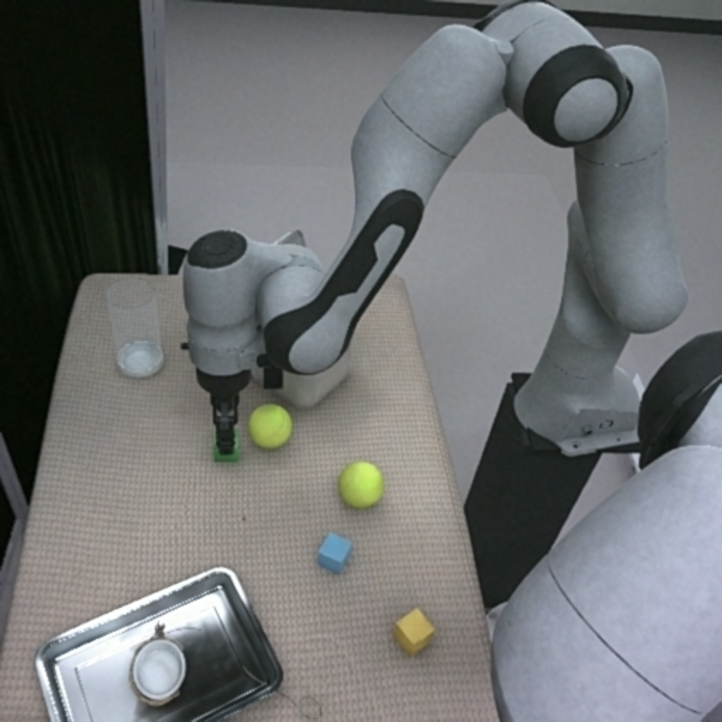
Question: What's the actual width across the yellow tennis ball @ (265, 430)? (Unit: m) Number only.
Answer: 0.066

Question: Would a 0.028m slot accommodate the yellow cube @ (411, 635) widthwise? Yes or no?
Answer: no

Question: Not the pixel distance, the real one: how far is the silver metal tray @ (64, 670) from the clear cup @ (134, 292)? (Unit: m) Number only.
Answer: 0.572

